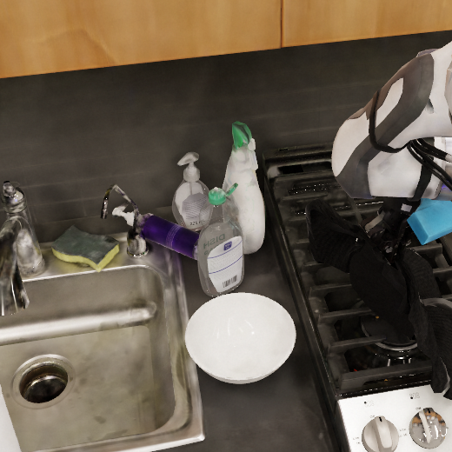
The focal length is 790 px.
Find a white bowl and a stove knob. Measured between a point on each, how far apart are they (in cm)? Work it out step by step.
White bowl: at (255, 334), depth ≈ 130.7 cm
Stove knob: at (422, 423), depth ≈ 110.1 cm
Gap in the image plane ≈ 24.8 cm
Depth gap = 130.7 − 110.1 = 20.6 cm
Distance = √(gap in the image plane² + depth gap²) = √(24.8² + 20.6²) = 32.2 cm
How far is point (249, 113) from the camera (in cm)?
150.7
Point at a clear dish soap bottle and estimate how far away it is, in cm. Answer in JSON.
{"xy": [229, 267], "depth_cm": 137.5}
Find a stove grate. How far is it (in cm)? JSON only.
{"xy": [311, 282], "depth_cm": 131.4}
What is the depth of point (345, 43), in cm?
145.2
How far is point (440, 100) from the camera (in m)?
0.680
